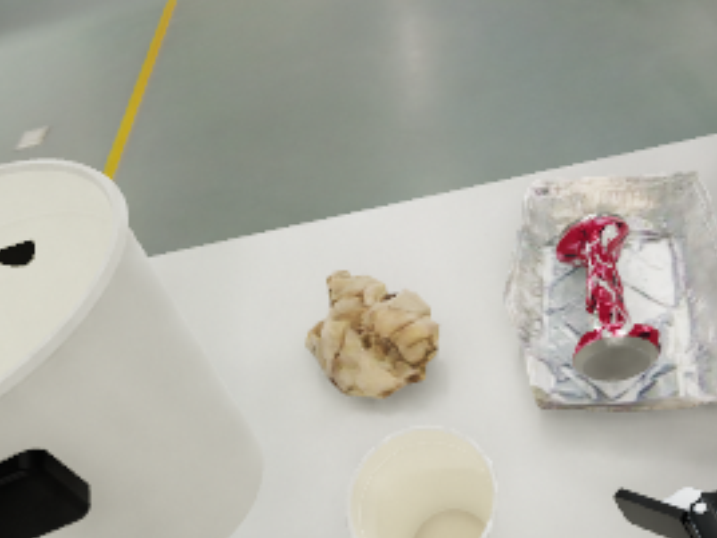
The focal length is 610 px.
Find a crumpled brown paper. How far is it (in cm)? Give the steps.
Position in the image: (365, 343)
Edges: (354, 396), (389, 294)
Span in the image = sqrt((389 - 354)^2 + (396 - 294)^2) = 108 px
Real span: about 8.2 cm
Distance = focal length * real span / span in the image = 610 * 8.2 / 108 = 46.3 cm
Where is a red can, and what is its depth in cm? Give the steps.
Position in the image: (584, 236)
Edges: (597, 214), (622, 380)
Span in the image = sqrt((622 - 597)^2 + (380 - 214)^2) = 168 px
Real span: about 12.3 cm
Distance = focal length * real span / span in the image = 610 * 12.3 / 168 = 44.7 cm
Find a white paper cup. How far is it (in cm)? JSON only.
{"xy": [405, 496], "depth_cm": 36.7}
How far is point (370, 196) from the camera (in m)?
1.786
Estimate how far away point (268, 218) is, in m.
1.814
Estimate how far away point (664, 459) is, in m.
0.398
